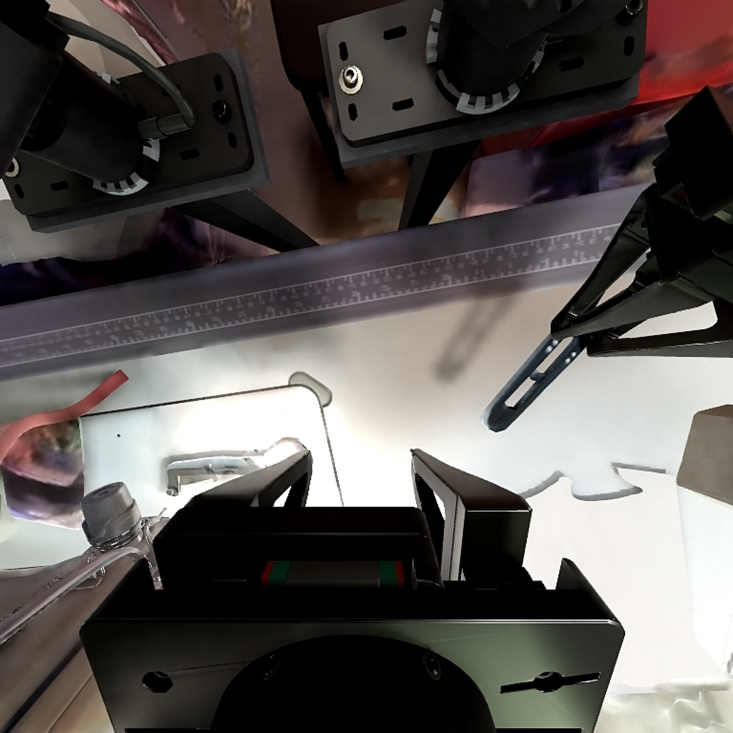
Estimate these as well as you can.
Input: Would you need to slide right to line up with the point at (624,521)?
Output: Yes
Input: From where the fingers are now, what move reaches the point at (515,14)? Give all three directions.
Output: 6.5 cm right, then 20.0 cm up, then 1.5 cm forward
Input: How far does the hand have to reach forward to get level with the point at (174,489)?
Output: 11.2 cm
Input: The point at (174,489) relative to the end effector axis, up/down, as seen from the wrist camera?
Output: 10.8 cm down
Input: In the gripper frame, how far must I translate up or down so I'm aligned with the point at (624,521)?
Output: 12.4 cm down
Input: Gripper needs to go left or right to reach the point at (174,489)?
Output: Left
